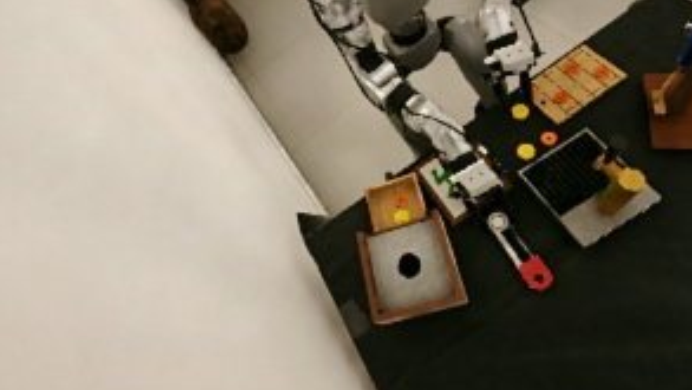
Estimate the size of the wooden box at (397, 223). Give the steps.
Actual size ~ 26.0 cm
Endpoints: (385, 172), (421, 314)
Size in the image = sqrt((421 - 385)**2 + (314 - 172)**2) = 146 px
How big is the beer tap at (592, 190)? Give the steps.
Actual size ~ 15.8 cm
Endpoints: (563, 144), (616, 227)
Size in the image = sqrt((616 - 563)**2 + (227 - 144)**2) = 98 px
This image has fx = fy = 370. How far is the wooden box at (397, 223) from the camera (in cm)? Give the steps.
Depth = focal length * actual size / size in the image = 370 * 26.0 / 146 = 65.9 cm
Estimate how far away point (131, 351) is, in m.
0.307
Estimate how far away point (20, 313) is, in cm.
25.4
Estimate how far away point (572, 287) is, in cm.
58.5
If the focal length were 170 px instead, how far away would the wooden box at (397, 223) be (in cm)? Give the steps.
Depth = focal length * actual size / size in the image = 170 * 26.0 / 146 = 30.3 cm
